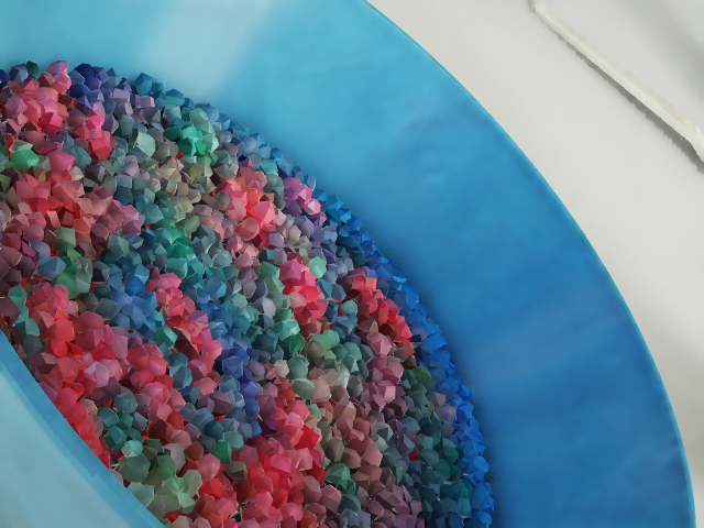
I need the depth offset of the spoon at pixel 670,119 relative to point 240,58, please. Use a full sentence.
Along the viewing axis, the spoon at pixel 670,119 lies beyond point 240,58 by 28.6 cm.
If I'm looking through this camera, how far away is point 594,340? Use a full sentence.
From the lens, point 594,340 is about 32.1 cm away.
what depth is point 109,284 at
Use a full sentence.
In camera coordinates, point 109,284 has a depth of 26.6 cm.
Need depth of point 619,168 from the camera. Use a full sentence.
In camera coordinates, point 619,168 has a depth of 55.8 cm.
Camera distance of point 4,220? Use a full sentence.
Along the camera's viewing axis, point 4,220 is 25.6 cm out.
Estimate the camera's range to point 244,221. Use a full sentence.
Measured from the camera, point 244,221 is 30.7 cm away.
